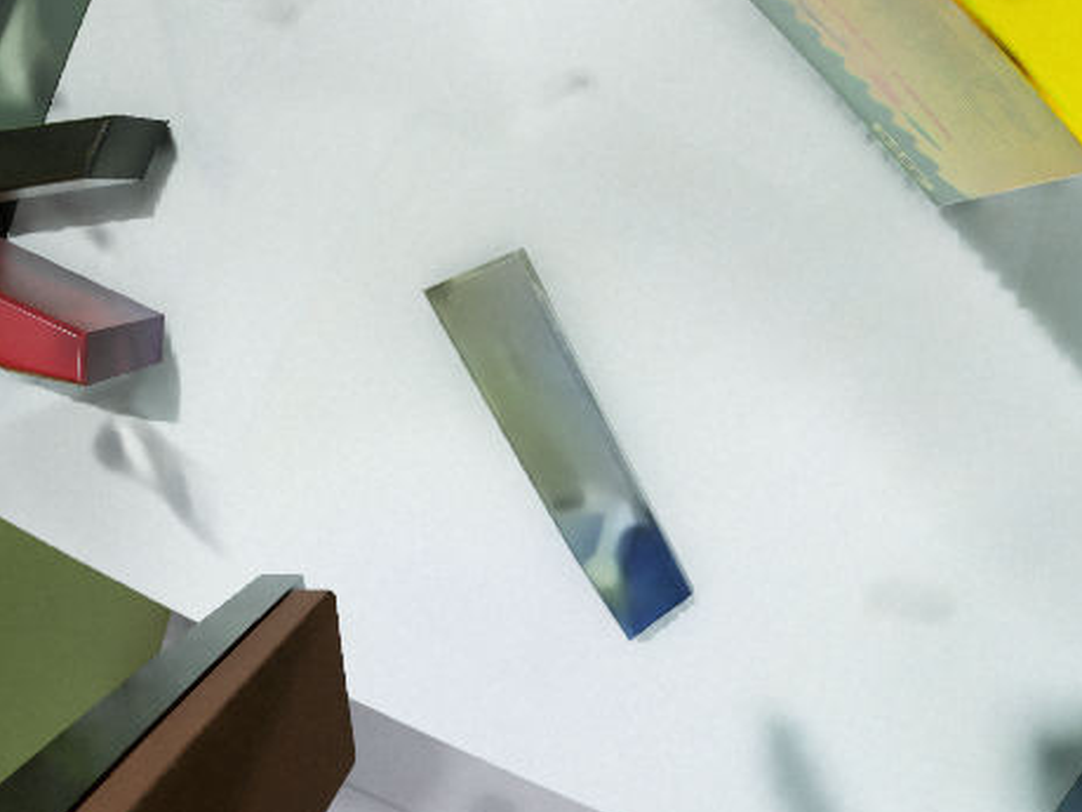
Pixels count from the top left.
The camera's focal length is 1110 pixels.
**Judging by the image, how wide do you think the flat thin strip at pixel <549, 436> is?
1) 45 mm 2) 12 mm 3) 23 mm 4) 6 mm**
3

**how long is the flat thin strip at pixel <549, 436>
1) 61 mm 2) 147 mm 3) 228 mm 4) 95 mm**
4

